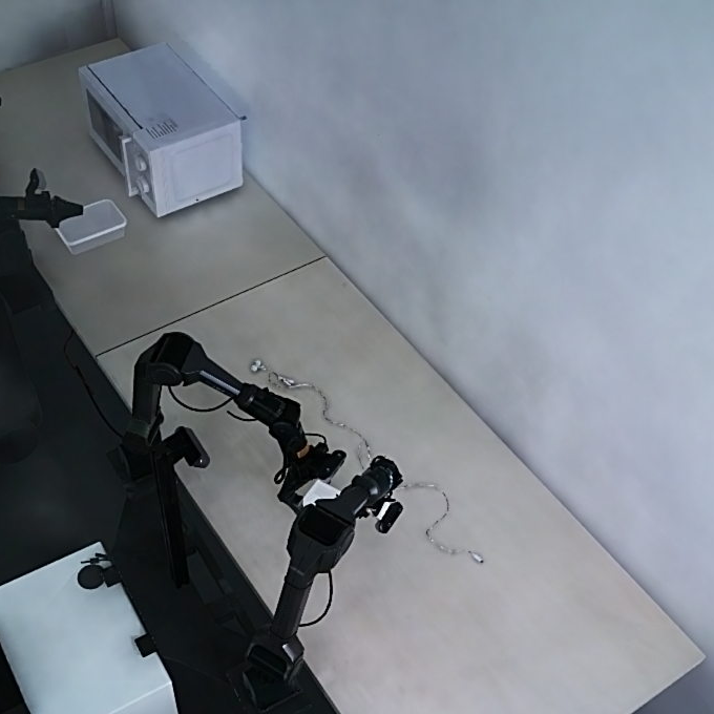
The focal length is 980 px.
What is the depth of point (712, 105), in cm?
143.9
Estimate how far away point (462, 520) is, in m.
2.20
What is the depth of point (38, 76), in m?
3.17
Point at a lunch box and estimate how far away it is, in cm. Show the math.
Position in the image: (101, 227)
Edges: (61, 238), (122, 214)
Apparent span = sqrt((122 - 61)**2 + (238 - 214)**2) = 66 px
Physical span ~ 18.1 cm
Depth = focal length * physical span / apparent span = 980 * 18.1 / 66 = 268.8 cm
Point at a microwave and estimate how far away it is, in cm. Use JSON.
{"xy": [135, 123], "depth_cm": 262.9}
